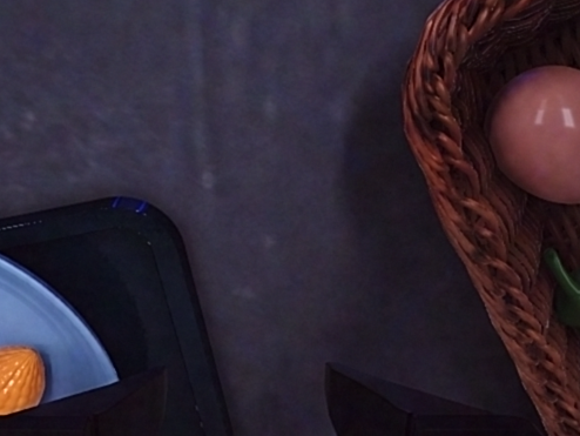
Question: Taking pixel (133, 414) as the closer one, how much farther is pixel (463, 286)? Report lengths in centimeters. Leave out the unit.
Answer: 13.9

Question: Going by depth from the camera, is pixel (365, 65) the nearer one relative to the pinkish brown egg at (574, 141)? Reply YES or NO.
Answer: NO.

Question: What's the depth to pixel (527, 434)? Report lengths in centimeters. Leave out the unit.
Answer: 12.5

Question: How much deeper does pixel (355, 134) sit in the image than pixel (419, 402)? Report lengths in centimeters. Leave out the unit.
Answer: 11.9

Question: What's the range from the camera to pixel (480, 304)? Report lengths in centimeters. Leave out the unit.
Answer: 29.5

